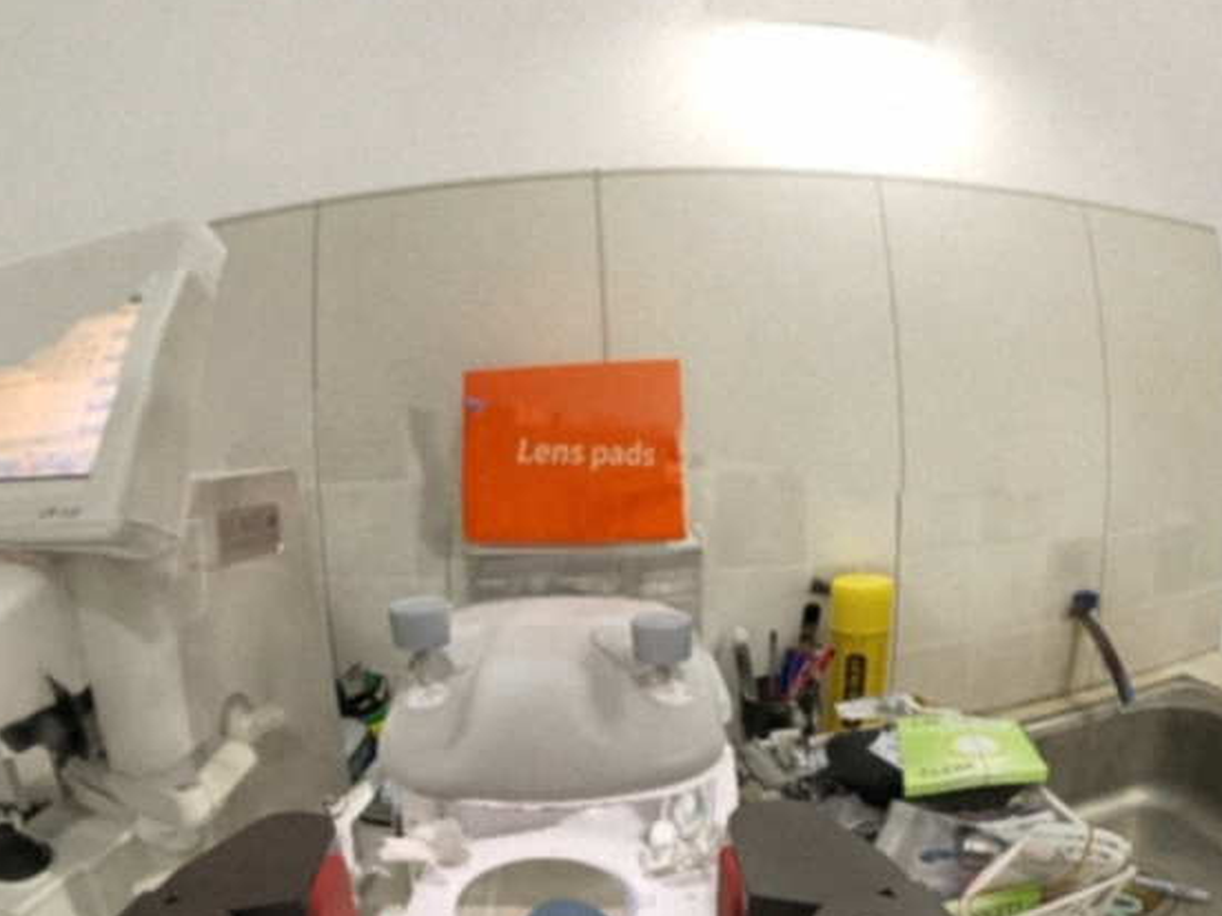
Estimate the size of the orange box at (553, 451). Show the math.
True size ≈ 19.1 cm
Edges: (461, 451), (685, 451)
Apparent size = 685 − 461 = 224 px
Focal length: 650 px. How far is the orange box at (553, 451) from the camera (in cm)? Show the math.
Distance from the camera = focal length × true size ÷ apparent size = 650 × 19.1 ÷ 224 = 55.4 cm
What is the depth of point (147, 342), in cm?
25.2
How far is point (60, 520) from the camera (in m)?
0.21
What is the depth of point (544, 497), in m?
0.54
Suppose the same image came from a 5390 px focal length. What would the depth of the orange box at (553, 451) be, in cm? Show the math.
Distance from the camera = focal length × true size ÷ apparent size = 5390 × 19.1 ÷ 224 = 459.6 cm
